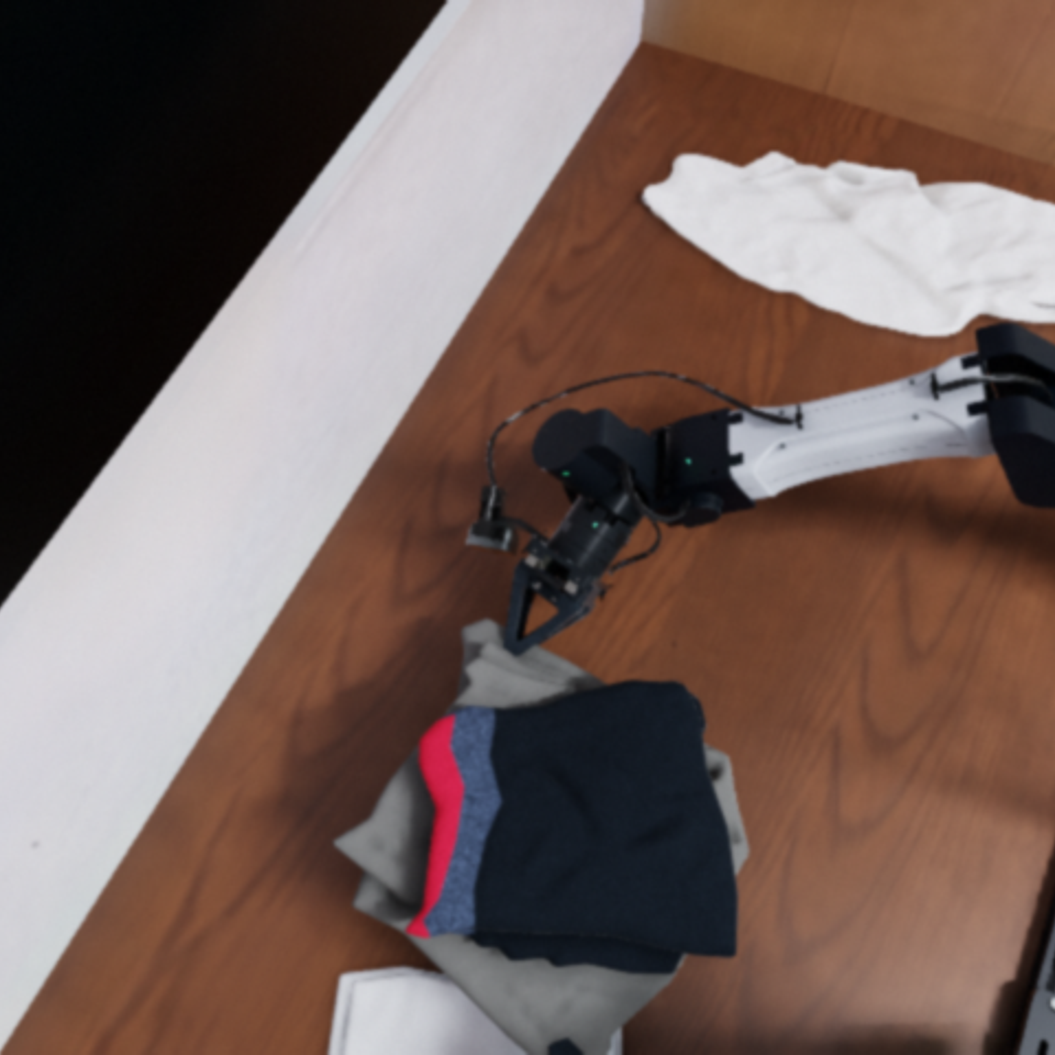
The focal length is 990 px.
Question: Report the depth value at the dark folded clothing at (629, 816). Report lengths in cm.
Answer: 74.3 cm.

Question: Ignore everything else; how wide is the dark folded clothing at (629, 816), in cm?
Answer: 22.3 cm.

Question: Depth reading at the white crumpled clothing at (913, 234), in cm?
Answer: 114.1 cm.

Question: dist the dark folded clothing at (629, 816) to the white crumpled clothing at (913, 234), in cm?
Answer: 80.4 cm.

